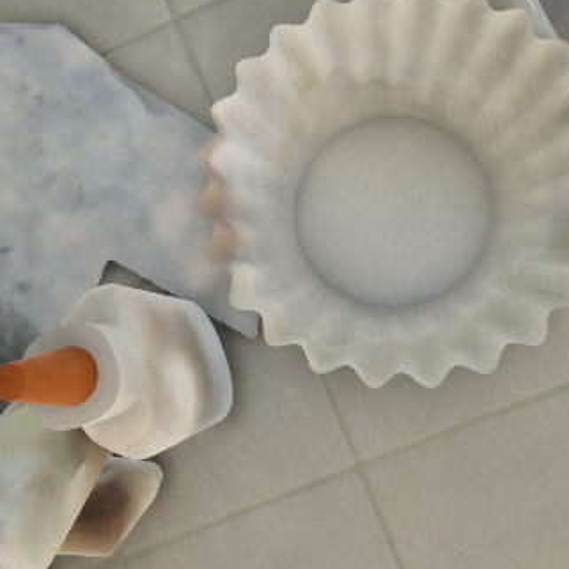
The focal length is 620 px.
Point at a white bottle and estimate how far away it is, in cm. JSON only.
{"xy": [133, 399], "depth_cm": 17.0}
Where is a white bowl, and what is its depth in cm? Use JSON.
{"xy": [381, 201], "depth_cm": 27.2}
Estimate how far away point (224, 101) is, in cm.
22.9
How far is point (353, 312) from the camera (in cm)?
25.6
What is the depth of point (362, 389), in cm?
26.4
